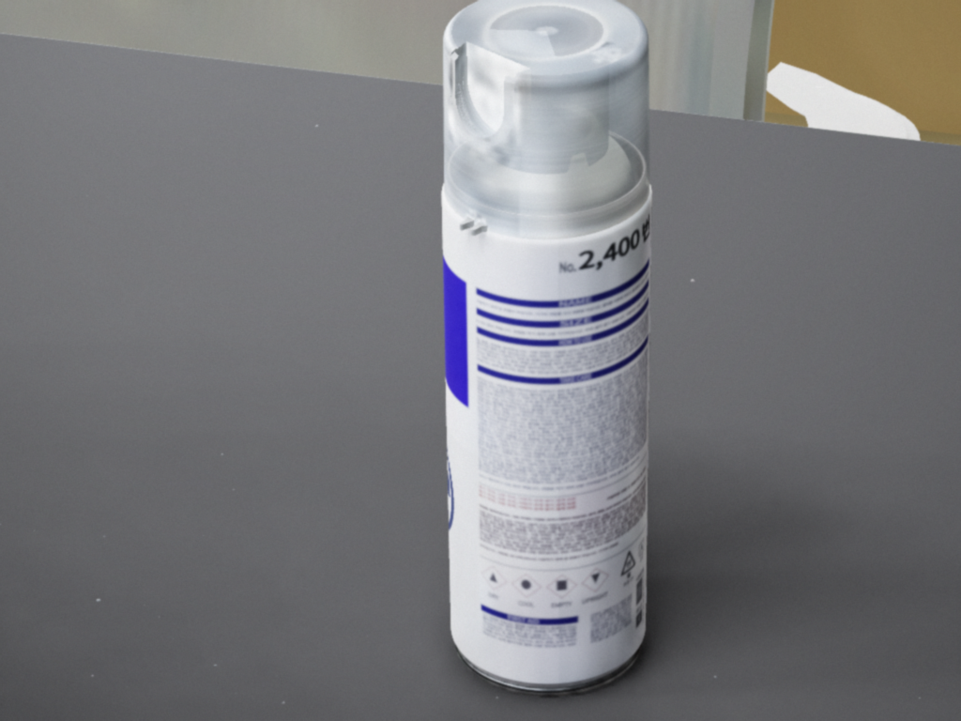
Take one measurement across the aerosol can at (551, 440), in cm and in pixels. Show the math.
Physical size ≈ 6.0 cm
Edge pixels: (446, 439), (648, 441)
Apparent size = √((648 − 446)² + (441 − 439)²) = 202 px
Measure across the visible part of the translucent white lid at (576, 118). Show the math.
Physical size ≈ 5.8 cm
Edge pixels: (443, 120), (649, 118)
Apparent size = √((649 − 443)² + (120 − 118)²) = 206 px
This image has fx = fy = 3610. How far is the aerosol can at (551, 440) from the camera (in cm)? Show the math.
Depth = focal length × physical size / apparent size = 3610 × 6.0 / 202 = 107.2 cm
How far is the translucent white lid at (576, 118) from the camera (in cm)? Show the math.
Depth = focal length × physical size / apparent size = 3610 × 5.8 / 206 = 101.6 cm
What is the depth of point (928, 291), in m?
1.30
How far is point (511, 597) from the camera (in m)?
1.08
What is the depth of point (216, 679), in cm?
110.6
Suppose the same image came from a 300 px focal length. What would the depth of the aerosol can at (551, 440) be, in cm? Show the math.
Depth = focal length × physical size / apparent size = 300 × 6.0 / 202 = 8.9 cm
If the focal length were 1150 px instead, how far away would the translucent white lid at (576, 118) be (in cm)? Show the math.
Depth = focal length × physical size / apparent size = 1150 × 5.8 / 206 = 32.4 cm
